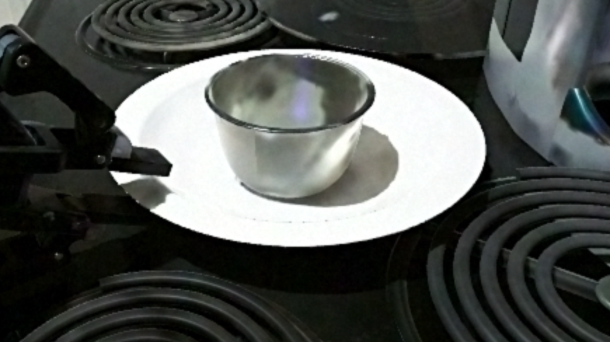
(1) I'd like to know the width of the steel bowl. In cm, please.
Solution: 8.5 centimeters
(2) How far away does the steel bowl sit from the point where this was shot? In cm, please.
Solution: 42.4 centimeters
